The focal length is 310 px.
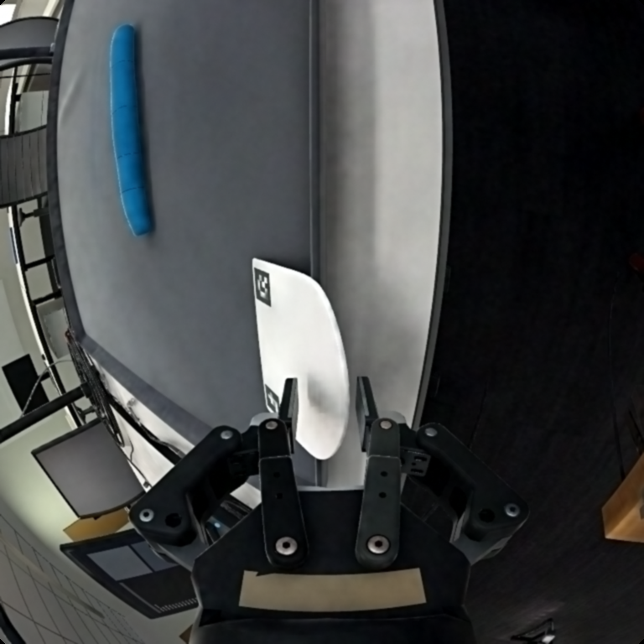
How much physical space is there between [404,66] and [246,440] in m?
0.183

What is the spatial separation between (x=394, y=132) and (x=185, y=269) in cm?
19.0

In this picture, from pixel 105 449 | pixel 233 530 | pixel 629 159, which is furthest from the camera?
pixel 105 449

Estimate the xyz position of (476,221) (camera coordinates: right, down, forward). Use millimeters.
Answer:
(392, -254, 695)

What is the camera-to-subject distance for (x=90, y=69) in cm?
24.1

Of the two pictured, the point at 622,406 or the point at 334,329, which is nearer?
the point at 334,329

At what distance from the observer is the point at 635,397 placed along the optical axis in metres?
0.228

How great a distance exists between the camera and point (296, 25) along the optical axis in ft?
0.384

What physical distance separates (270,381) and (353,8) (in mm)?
241

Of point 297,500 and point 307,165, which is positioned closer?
point 297,500

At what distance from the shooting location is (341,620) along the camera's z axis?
0.039m

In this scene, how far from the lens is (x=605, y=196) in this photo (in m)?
0.481

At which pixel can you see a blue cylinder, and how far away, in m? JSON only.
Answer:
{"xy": [122, 43], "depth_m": 0.169}

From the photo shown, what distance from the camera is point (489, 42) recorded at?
0.475 m

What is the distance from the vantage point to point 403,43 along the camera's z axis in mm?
101

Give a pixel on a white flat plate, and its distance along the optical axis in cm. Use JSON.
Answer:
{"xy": [314, 355], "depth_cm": 15.8}

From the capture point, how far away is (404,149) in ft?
0.408

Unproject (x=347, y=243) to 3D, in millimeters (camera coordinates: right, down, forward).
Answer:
(13, -41, 158)

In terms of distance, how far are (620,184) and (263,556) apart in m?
0.912
